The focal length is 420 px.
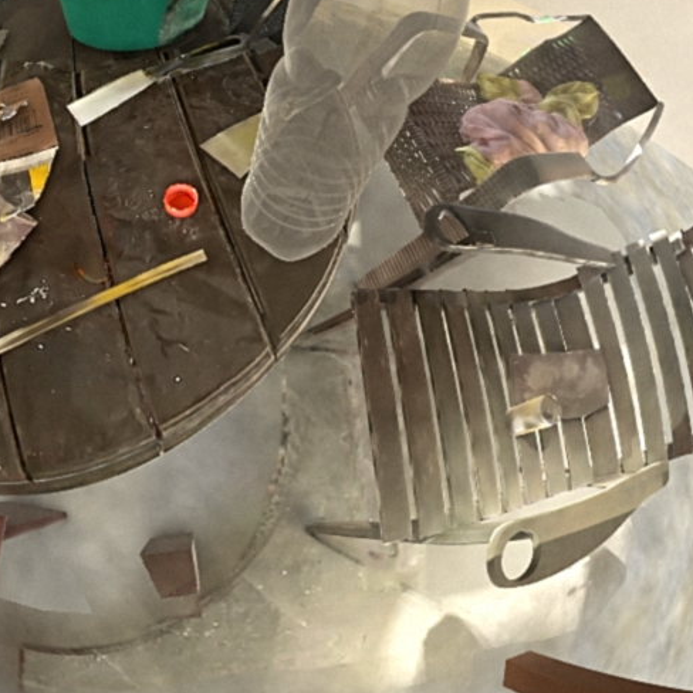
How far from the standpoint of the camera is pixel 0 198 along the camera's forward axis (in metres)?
0.268

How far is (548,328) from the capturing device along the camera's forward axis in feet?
2.828

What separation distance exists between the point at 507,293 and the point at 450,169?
0.314 metres

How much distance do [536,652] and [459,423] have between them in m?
0.921

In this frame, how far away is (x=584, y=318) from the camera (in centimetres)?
83.2

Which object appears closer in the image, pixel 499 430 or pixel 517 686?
pixel 499 430

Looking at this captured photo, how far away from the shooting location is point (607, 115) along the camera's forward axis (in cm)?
88.9

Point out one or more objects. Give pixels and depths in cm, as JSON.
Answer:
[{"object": "putty knife", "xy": [93, 107], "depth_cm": 25.7}, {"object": "clear plastic bottle", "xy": [342, 98], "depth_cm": 18.0}, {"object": "slatted armchair", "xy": [567, 546], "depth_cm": 52.9}, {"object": "woven armchair", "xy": [584, 60], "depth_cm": 93.0}]

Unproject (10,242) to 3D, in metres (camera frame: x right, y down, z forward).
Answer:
(-0.281, -0.078, 0.267)

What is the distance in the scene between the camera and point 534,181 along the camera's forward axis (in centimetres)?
74.7

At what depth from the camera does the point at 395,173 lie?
38.55 inches

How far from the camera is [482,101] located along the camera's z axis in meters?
1.101

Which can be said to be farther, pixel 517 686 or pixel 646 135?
pixel 517 686

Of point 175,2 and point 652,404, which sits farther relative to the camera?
point 652,404

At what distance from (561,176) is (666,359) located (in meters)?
0.446

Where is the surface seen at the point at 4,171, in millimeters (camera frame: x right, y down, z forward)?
(-317, -152, 275)

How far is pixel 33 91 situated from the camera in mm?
311

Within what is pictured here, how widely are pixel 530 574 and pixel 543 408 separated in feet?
0.964
